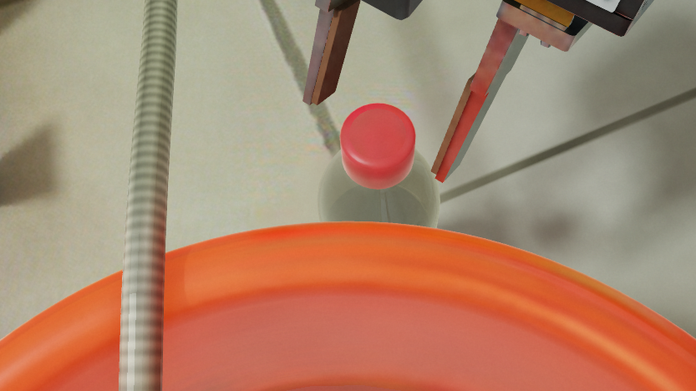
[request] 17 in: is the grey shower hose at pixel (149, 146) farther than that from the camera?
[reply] No
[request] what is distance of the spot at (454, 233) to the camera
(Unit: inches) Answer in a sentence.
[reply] The camera is 10.3 in from the spot at (454, 233).
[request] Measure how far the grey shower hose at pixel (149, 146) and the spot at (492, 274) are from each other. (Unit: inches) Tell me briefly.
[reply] Estimated: 4.5 in.
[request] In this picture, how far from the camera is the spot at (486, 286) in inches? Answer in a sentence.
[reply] The depth is 9.9 in.
